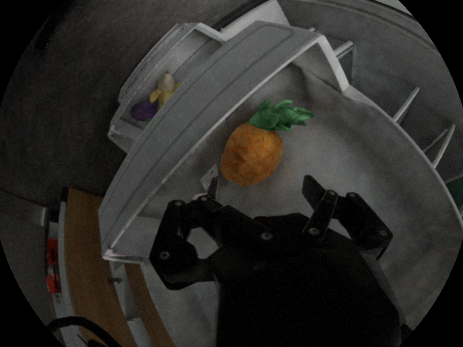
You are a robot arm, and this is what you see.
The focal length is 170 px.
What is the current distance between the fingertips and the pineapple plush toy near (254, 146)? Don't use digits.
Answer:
Four centimetres.
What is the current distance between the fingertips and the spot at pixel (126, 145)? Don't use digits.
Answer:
Forty-five centimetres.
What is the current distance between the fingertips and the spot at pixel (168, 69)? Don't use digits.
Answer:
Forty-three centimetres.
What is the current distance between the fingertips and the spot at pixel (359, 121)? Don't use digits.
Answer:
Fifteen centimetres.
